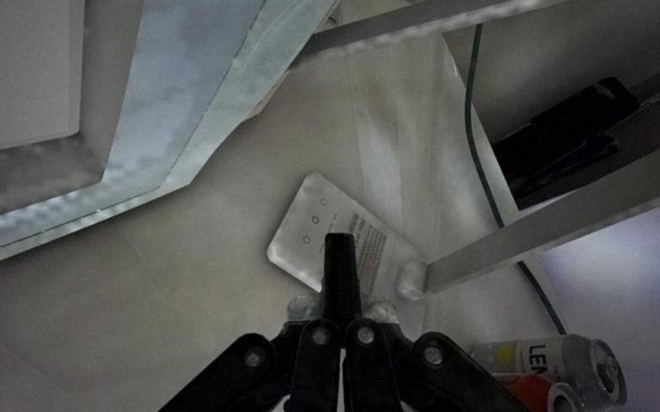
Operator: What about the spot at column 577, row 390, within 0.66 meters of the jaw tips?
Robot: yes
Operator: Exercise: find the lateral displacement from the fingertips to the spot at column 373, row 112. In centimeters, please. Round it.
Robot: Should be 6 centimeters to the right.
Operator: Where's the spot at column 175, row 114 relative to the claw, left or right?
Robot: Left, that's it.
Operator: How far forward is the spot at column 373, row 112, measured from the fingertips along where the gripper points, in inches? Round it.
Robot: 13 inches from the fingertips.
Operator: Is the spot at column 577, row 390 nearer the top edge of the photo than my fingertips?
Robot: No.
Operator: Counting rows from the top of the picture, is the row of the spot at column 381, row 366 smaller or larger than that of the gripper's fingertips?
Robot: The row number is larger for the spot at column 381, row 366.
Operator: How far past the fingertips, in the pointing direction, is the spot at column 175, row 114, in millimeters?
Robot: 45 millimeters.
